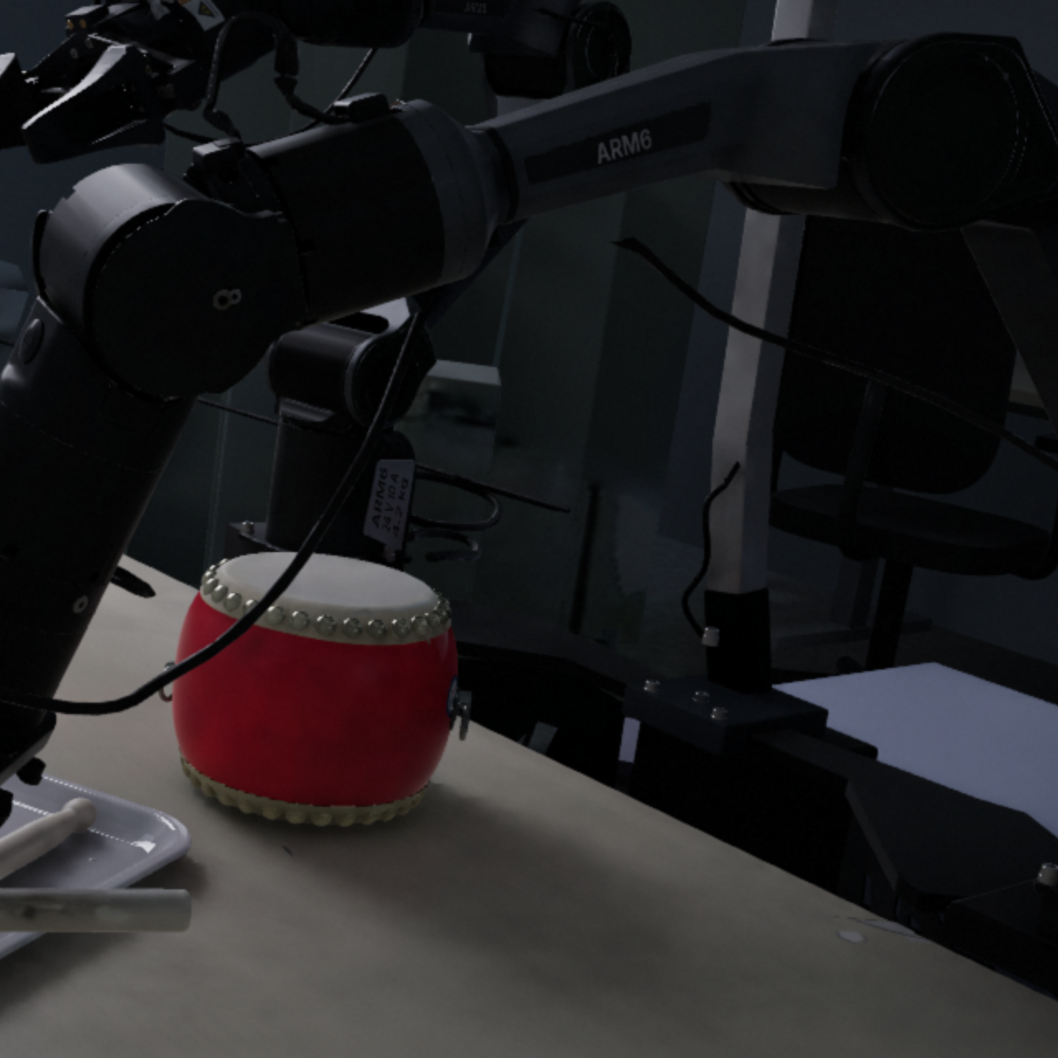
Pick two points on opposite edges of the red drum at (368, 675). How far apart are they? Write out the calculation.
Physical size: about 14.3 cm
Endpoints: (223, 804), (449, 605)
Size in the image = sqrt((449 - 223)^2 + (804 - 605)^2) = 301 px
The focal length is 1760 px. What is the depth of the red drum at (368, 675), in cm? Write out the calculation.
Distance = focal length * physical size / size in the image = 1760 * 14.3 / 301 = 83.6 cm
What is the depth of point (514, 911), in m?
0.76
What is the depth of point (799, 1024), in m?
0.69
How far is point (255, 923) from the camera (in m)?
0.72
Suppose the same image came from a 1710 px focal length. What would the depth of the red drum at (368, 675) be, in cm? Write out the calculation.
Distance = focal length * physical size / size in the image = 1710 * 14.3 / 301 = 81.2 cm
